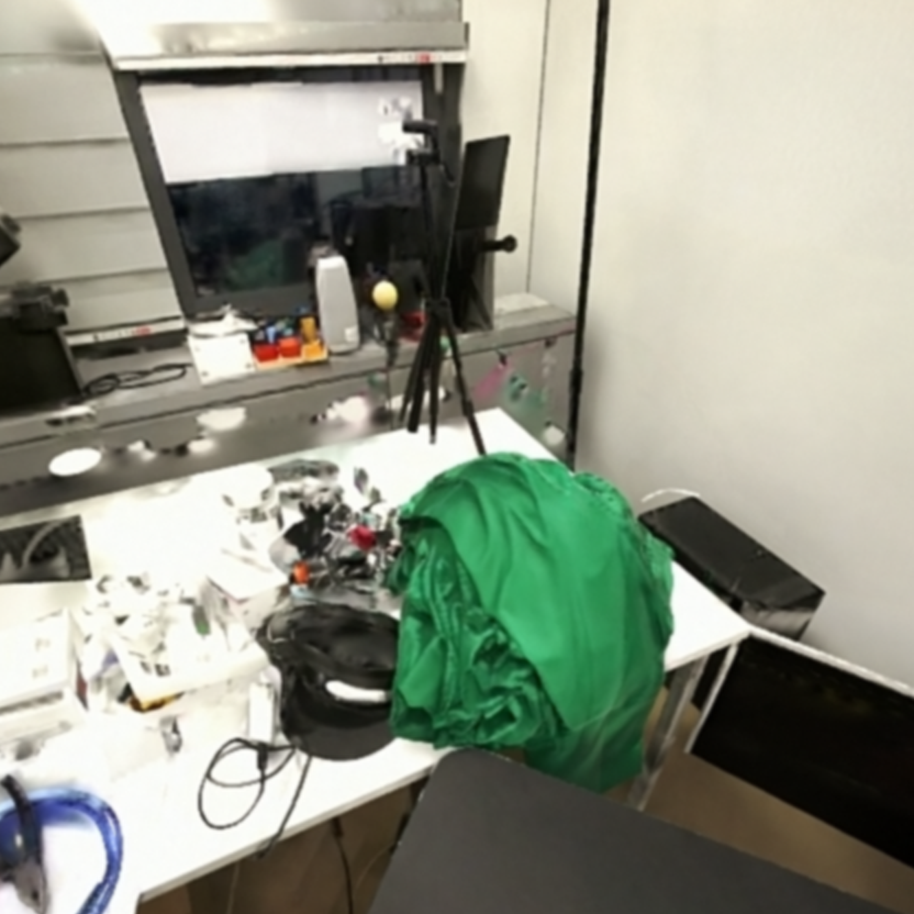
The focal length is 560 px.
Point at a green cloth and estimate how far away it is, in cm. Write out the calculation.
Location: (531, 571)
Opposite edges: (492, 750), (565, 466)
Span in the image = sqrt((565 - 492)^2 + (750 - 466)^2) = 293 px
Real span ≈ 40.7 cm
Distance = focal length * real span / span in the image = 560 * 40.7 / 293 = 77.8 cm
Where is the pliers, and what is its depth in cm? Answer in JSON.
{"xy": [24, 878], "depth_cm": 60.9}
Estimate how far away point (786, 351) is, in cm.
132.0
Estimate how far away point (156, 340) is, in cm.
168.1
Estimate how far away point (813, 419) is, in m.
1.308
